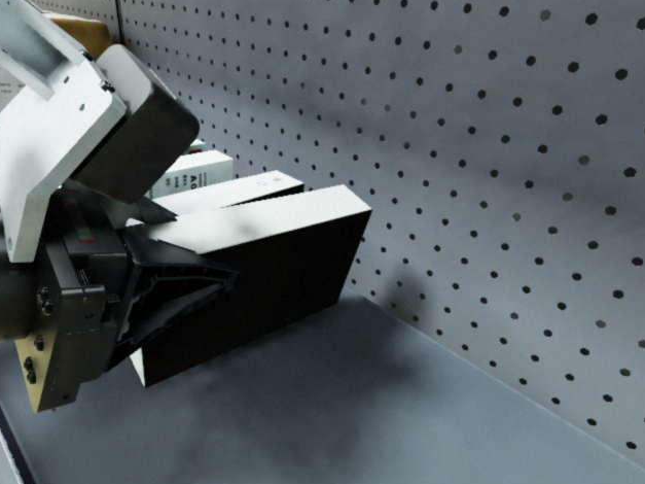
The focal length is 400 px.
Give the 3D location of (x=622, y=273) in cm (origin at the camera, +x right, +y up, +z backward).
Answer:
(19.2, -2.0, -25.8)

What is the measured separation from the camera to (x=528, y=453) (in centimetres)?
26.2

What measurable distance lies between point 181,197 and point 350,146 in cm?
15.9

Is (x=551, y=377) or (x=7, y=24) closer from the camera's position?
(x=7, y=24)

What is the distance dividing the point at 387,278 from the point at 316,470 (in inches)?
7.65

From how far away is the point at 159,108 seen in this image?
0.420ft

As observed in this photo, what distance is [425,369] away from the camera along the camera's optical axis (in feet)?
1.04

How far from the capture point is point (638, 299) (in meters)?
0.26

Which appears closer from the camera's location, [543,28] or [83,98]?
[83,98]

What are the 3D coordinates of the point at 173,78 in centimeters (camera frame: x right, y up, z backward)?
(-20.1, 21.9, -54.2)

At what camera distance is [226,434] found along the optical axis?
25.2 cm

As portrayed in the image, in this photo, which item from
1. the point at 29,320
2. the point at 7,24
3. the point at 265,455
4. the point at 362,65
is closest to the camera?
the point at 7,24

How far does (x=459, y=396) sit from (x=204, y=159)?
12.02 inches

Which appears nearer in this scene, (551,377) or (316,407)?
(316,407)

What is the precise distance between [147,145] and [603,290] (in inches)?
11.31

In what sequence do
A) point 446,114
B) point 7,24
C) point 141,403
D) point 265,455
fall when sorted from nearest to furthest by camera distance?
point 7,24 < point 265,455 < point 141,403 < point 446,114

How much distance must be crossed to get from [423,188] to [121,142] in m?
0.26

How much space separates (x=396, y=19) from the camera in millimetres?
307

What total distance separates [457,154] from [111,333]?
262mm

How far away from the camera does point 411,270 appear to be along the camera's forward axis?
1.211ft

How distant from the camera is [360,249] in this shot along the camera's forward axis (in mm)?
404

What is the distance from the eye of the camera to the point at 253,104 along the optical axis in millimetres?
451

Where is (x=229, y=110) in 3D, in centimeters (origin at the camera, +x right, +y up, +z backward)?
(-11.1, 15.7, -48.2)
